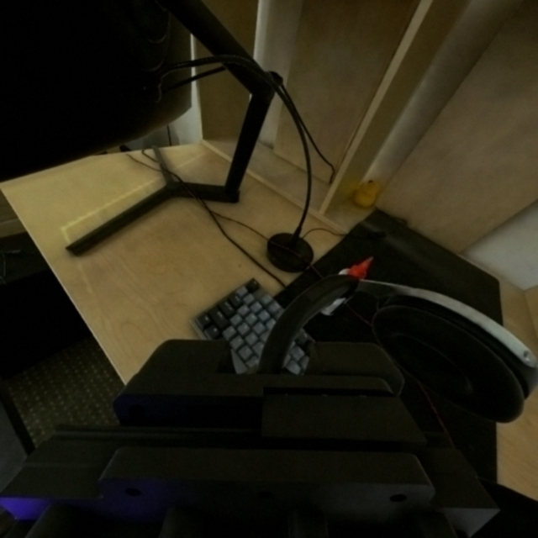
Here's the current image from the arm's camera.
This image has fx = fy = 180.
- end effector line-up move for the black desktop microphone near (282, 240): Right by 3.2cm, then up by 3.3cm
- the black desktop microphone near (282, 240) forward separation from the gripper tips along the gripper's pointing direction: 33.2cm
